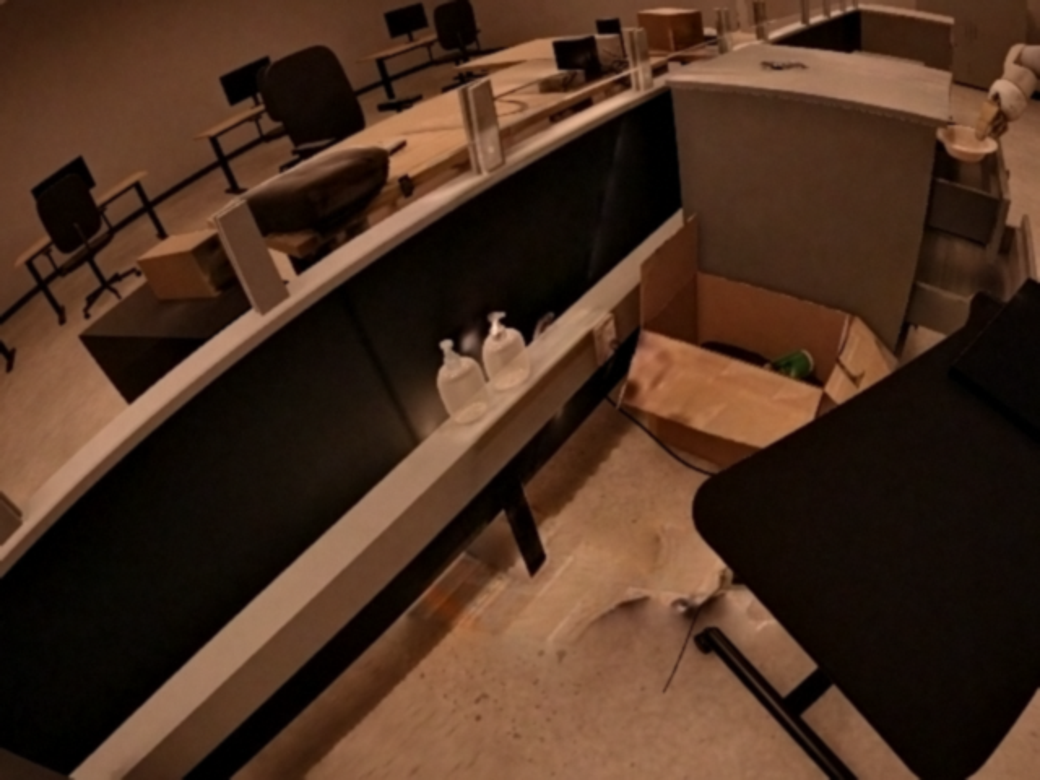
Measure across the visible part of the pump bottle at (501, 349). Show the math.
Actual size ≈ 8.4 cm
Edge pixels: (482, 355), (524, 344)
Size in pixels = √((524 − 482)² + (355 − 344)²) = 43 px
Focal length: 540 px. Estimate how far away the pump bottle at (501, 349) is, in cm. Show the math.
Distance = focal length × actual size ÷ size in pixels = 540 × 8.4 ÷ 43 = 105.5 cm
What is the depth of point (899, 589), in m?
0.397
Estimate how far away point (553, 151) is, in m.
0.989
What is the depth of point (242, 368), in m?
0.674
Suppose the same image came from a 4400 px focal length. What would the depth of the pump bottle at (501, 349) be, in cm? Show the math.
Distance = focal length × actual size ÷ size in pixels = 4400 × 8.4 ÷ 43 = 859.5 cm
